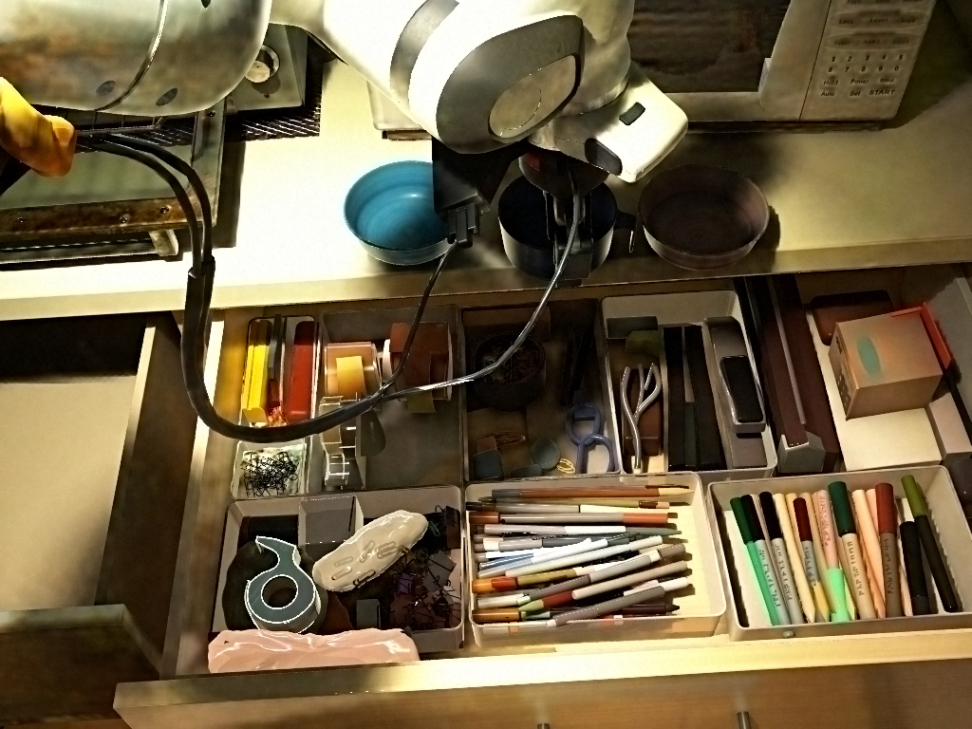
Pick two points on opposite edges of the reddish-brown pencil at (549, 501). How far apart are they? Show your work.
Real span ≈ 18.2 cm
Endpoints: (478, 499), (669, 505)
Apparent span = √((669 − 478)² + (505 − 499)²) = 191 px
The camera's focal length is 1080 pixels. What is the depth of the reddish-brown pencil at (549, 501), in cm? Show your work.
Distance = focal length × real span / apparent span = 1080 × 18.2 / 191 = 102.9 cm
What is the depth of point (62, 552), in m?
1.100
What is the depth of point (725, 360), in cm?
109.1
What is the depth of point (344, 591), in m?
1.017
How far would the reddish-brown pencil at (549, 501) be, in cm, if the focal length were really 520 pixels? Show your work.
Distance = focal length × real span / apparent span = 520 × 18.2 / 191 = 49.5 cm
